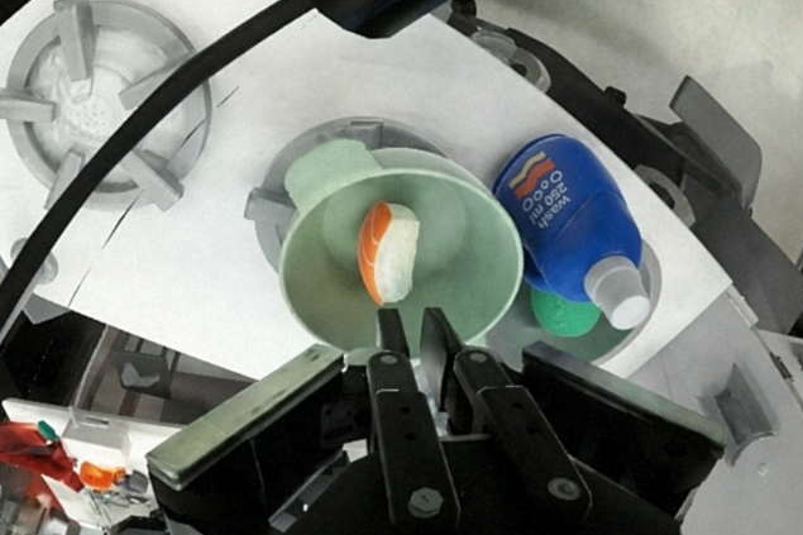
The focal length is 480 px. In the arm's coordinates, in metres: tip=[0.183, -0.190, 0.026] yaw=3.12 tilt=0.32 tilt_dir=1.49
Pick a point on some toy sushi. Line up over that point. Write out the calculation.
Toy sushi: pixel (396, 228)
Spot straight below the gripper: (390, 224)
Gap right in the image: about 0.003 m
Gap up in the image: about -0.003 m
Image right, in the arm's axes = (cos(yaw), sin(yaw)) = (cos(3.12), sin(3.12)) = (-1.000, 0.022)
Image up, in the arm's axes = (-sin(yaw), cos(yaw)) = (-0.022, -1.000)
Move = gap right * image right + gap up * image up = 0.003 * (-1.000, 0.022) + (-0.003) * (-0.022, -1.000) = (-0.003, 0.003) m
Target = tip + move = (0.183, -0.190) + (-0.003, 0.003) = (0.180, -0.187) m
Length of the move = sqrt((-0.003)^2 + 0.003^2) = 0.004 m
Lined up already (within 0.02 m)? 0.004 < 0.02, so yes
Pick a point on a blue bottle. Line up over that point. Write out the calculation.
Blue bottle: pixel (577, 220)
Spot straight below the gripper: (390, 224)
Gap right in the image: about 0.084 m
Gap up in the image: about 0.022 m
Image right, in the arm's axes = (cos(yaw), sin(yaw)) = (cos(3.12), sin(3.12)) = (-1.000, 0.022)
Image up, in the arm's axes = (-sin(yaw), cos(yaw)) = (-0.022, -1.000)
Move = gap right * image right + gap up * image up = 0.084 * (-1.000, 0.022) + 0.022 * (-0.022, -1.000) = (-0.084, -0.020) m
Target = tip + move = (0.183, -0.190) + (-0.084, -0.020) = (0.099, -0.210) m
Length of the move = sqrt((-0.084)^2 + (-0.020)^2) = 0.086 m
Lined up already (within 0.02 m)? 0.086 >= 0.02, so no
